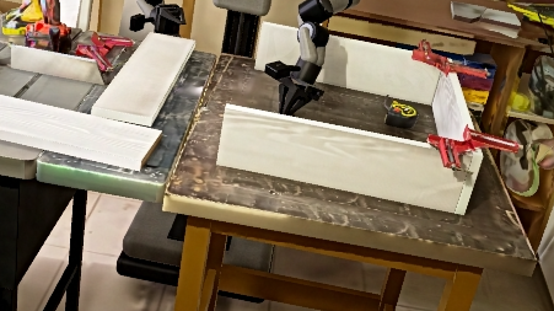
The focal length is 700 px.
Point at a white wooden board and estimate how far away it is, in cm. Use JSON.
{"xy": [407, 165], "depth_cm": 131.5}
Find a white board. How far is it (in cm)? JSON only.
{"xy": [52, 130], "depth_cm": 131.9}
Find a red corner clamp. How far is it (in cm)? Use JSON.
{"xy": [98, 49], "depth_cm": 170.5}
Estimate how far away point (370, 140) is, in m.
1.302
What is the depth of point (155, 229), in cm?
224.4
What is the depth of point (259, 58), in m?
1.814
